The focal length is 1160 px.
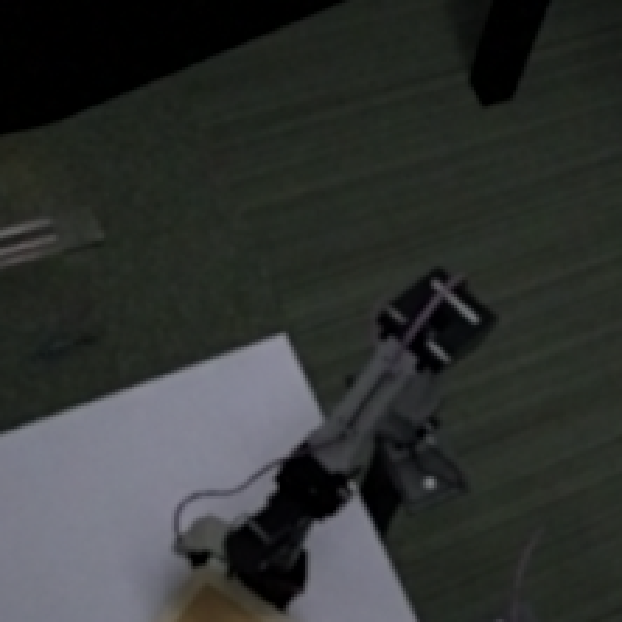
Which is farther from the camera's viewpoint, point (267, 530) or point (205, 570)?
point (205, 570)

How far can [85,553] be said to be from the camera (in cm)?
154.4

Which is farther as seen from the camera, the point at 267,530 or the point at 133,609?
the point at 133,609

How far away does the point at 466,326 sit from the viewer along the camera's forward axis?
1262 mm

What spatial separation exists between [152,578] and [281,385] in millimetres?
324

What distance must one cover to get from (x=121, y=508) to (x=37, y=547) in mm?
115

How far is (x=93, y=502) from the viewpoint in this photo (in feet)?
5.170

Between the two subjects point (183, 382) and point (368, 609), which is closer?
point (368, 609)

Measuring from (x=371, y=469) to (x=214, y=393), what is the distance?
0.299m

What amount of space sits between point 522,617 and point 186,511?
1.561 feet

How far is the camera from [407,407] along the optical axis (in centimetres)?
146.5

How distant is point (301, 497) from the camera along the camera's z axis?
1375 mm

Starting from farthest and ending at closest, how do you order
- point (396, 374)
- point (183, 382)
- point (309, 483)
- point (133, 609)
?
point (183, 382) > point (133, 609) > point (309, 483) > point (396, 374)

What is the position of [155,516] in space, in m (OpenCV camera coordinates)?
(-0.206, 0.276, 1.573)

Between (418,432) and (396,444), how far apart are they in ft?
0.339

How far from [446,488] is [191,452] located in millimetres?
355

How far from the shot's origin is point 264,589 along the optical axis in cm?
148.9

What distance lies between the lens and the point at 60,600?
1515 millimetres

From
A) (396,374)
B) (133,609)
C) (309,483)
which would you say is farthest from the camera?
(133,609)

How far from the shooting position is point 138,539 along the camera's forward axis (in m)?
1.558

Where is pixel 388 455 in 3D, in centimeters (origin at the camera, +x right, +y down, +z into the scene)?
(10.7, 20.3, 161.8)

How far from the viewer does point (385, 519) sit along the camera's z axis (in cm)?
196.2

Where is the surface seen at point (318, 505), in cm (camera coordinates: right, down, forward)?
(0.8, 22.6, 134.3)
